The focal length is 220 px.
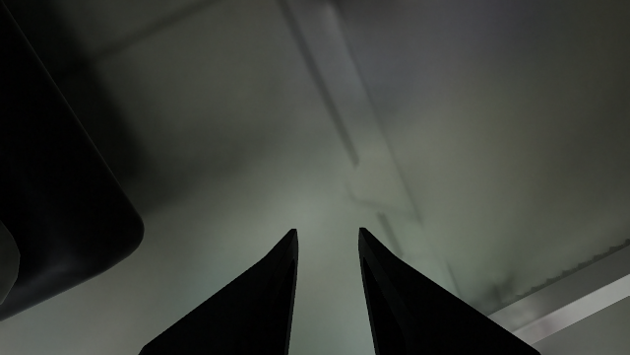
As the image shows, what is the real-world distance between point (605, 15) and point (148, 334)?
639 millimetres

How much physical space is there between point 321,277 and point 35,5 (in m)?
0.393

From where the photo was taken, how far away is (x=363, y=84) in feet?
0.767

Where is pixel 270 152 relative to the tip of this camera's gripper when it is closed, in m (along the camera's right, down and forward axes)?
(-0.056, -0.059, 0.121)

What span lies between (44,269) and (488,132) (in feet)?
1.311

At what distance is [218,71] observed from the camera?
0.221 metres

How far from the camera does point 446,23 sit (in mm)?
231

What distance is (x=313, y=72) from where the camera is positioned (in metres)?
0.228

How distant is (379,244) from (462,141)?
228mm

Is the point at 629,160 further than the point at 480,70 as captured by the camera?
Yes

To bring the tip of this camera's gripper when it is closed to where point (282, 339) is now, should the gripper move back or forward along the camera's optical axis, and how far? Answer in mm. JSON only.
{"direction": "back", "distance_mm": 31}

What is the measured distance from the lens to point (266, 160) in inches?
9.36

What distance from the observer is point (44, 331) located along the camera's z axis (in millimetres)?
248

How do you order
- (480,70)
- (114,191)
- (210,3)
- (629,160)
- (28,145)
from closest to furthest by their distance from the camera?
(28,145)
(114,191)
(210,3)
(480,70)
(629,160)

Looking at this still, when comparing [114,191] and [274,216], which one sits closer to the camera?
[114,191]

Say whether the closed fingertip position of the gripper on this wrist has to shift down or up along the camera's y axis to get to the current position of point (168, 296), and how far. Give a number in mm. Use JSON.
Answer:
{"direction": "down", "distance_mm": 106}

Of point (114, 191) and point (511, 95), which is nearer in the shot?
point (114, 191)

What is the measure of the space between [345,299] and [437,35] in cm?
31.9

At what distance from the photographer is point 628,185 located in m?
0.276

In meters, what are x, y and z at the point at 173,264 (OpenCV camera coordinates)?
(-0.161, 0.099, 0.247)

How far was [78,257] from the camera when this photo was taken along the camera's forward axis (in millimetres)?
137

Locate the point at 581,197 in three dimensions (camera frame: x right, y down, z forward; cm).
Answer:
(33.6, 2.5, 27.3)

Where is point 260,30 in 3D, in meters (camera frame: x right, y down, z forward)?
(-0.055, -0.148, 0.219)

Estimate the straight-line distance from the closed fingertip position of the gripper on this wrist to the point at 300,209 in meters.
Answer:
0.135

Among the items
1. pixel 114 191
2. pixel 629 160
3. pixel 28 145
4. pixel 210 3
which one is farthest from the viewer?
pixel 629 160

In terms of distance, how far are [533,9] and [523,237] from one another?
262 millimetres

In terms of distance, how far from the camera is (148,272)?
0.247 metres
